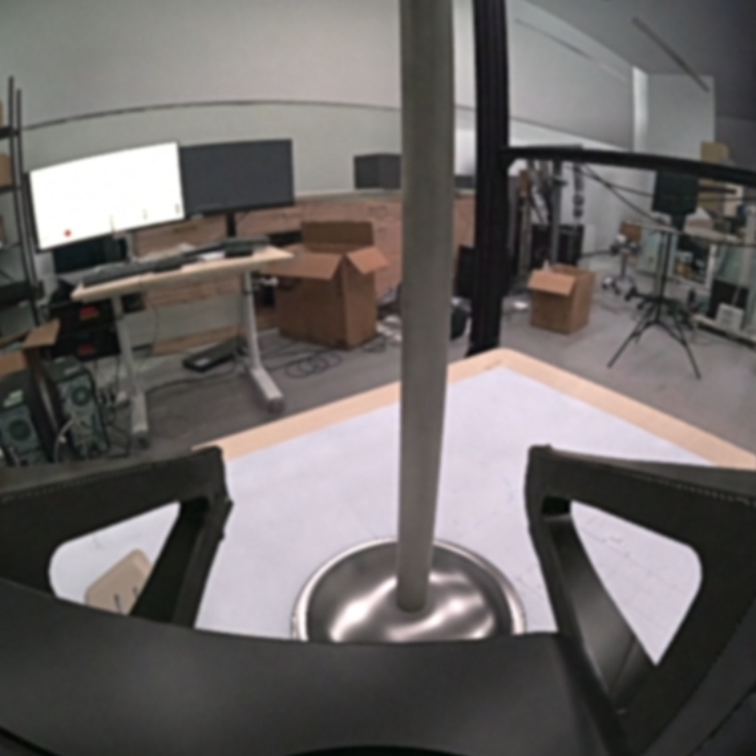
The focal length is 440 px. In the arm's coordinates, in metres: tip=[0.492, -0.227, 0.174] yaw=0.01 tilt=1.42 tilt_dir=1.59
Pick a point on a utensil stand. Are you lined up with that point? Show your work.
Utensil stand: at (405, 566)
Going straight down, the gripper lands at: (382, 741)
Offset right in the image ≈ 0.013 m
Offset up in the image ≈ 0.077 m
Image right, in the arm's axes = (cos(yaw), sin(yaw)) = (cos(0.01), sin(0.01)) = (1.000, 0.010)
Image up, in the arm's axes = (-sin(yaw), cos(yaw)) = (-0.010, 1.000)
Move = offset right × image right + offset up × image up = 0.013 × (1.000, 0.010) + 0.077 × (-0.010, 1.000) = (0.012, 0.077) m
New position = tip + move = (0.492, -0.227) + (0.012, 0.077) = (0.504, -0.150) m
Distance to move = √(0.012² + 0.077²) = 0.078 m
Lined up (within 0.02 m)? 0.078 ≥ 0.02, so no
